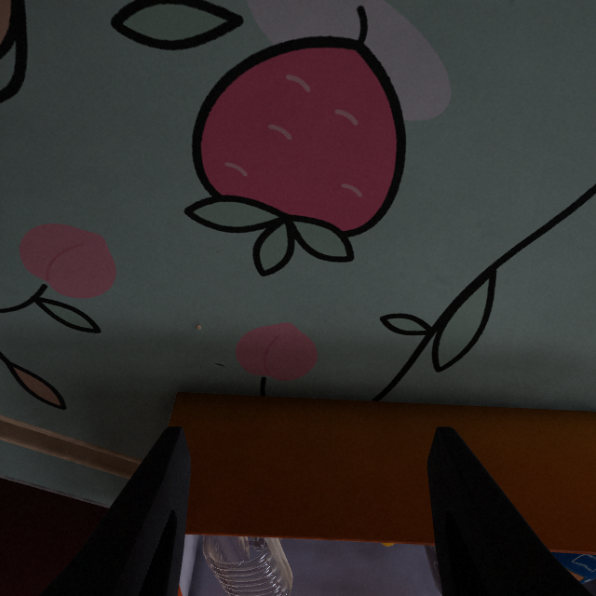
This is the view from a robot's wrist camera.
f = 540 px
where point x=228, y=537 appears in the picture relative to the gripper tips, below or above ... below
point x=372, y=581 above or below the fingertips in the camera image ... below
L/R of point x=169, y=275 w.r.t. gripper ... left
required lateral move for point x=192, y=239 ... left
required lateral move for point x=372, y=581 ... right
